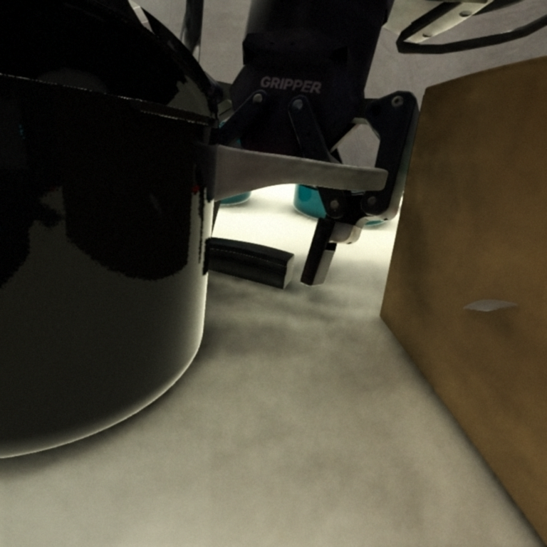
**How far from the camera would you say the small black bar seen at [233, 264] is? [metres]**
Relative to the camera, the small black bar seen at [233, 264] sits at a depth of 0.212 meters.

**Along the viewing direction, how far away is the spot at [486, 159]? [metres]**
From the lens, the spot at [486, 159] is about 0.109 meters away.

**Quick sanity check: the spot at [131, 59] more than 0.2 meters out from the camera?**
No

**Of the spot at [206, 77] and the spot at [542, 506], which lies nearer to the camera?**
In this photo, of the spot at [206, 77] and the spot at [542, 506], the one closer to the camera is the spot at [542, 506].

